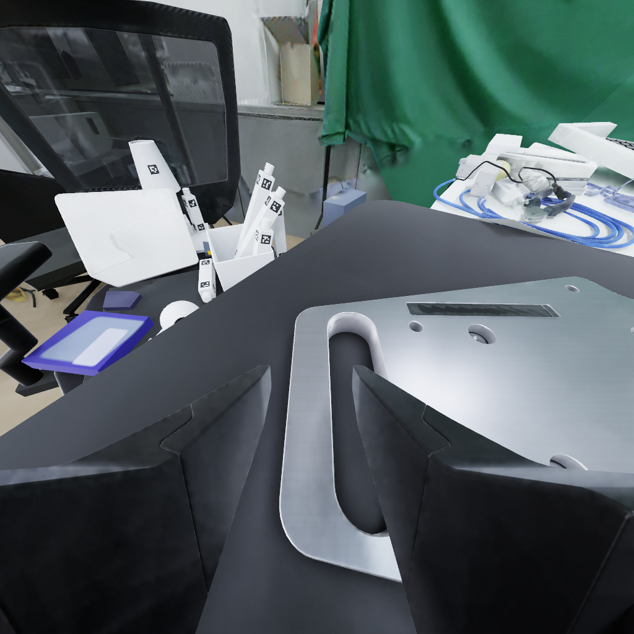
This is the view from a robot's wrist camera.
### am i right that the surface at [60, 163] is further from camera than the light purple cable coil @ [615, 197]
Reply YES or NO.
YES

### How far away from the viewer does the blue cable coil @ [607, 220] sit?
About 35.2cm

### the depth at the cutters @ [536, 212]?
About 35.8cm

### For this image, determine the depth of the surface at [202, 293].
About 51.1cm

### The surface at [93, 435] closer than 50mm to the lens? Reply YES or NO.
NO

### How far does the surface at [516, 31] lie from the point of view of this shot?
About 68.1cm

